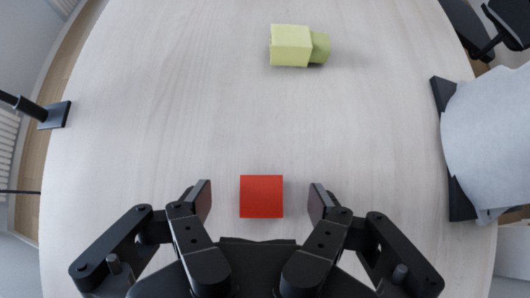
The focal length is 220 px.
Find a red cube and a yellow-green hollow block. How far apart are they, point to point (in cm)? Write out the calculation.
Red cube: pixel (263, 191), depth ~ 15.3 cm
Yellow-green hollow block: pixel (302, 48), depth ~ 17.5 cm
Difference in the image plane ~ 12.8 cm
Depth difference = 17.5 - 15.3 = 2.2 cm
Straight-line distance = sqrt(difference in the image plane**2 + depth difference**2) = sqrt(12.8**2 + 2.2**2) = 13.0 cm
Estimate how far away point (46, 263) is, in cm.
17.1
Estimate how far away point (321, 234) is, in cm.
7.9
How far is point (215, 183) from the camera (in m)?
0.185
